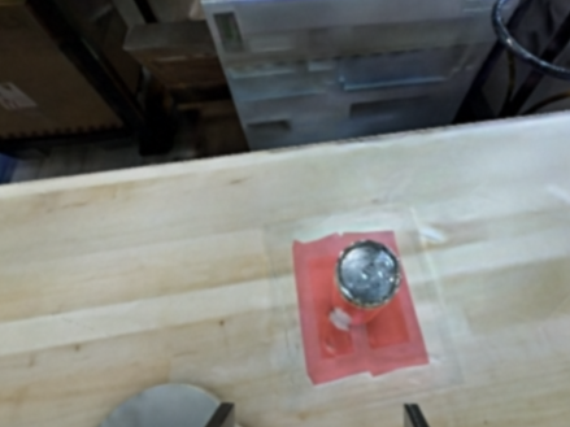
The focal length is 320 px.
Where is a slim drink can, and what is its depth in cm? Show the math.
Position in the image: (355, 295)
Opposite edges: (339, 257), (386, 304)
Apparent size = sqrt((386 - 339)^2 + (304 - 257)^2) = 66 px
Actual size ≈ 5.0 cm
Depth = focal length * actual size / apparent size = 320 * 5.0 / 66 = 24.2 cm
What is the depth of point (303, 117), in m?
1.181
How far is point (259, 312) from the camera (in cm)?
36.1
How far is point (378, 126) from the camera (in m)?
1.296
